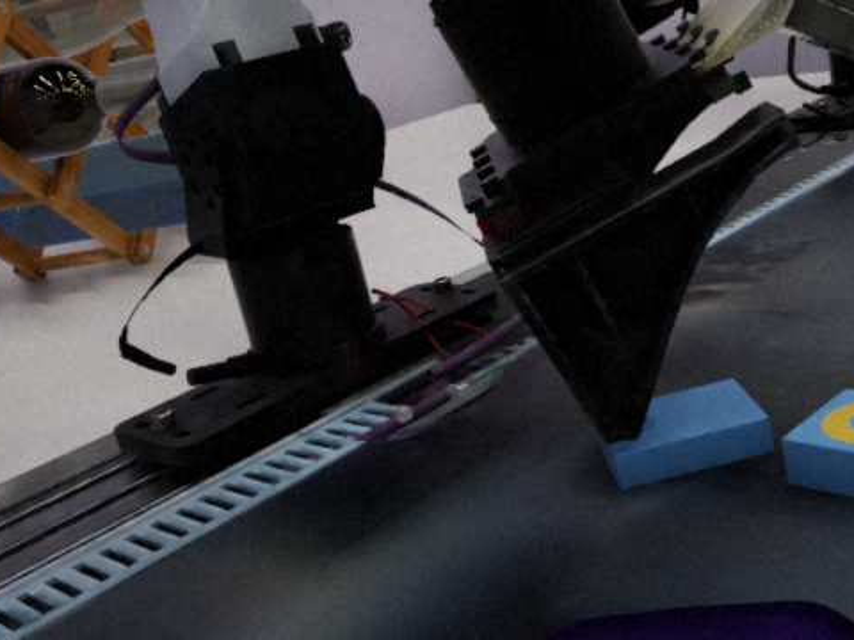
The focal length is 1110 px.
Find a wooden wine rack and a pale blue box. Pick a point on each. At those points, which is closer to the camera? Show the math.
Wooden wine rack: at (31, 267), depth ≈ 99.3 cm
Pale blue box: at (725, 432), depth ≈ 38.5 cm
Compare the depths: 38.5 < 99.3
Answer: pale blue box
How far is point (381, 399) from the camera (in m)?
0.526
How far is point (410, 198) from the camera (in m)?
0.564
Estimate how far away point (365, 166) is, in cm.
51.1
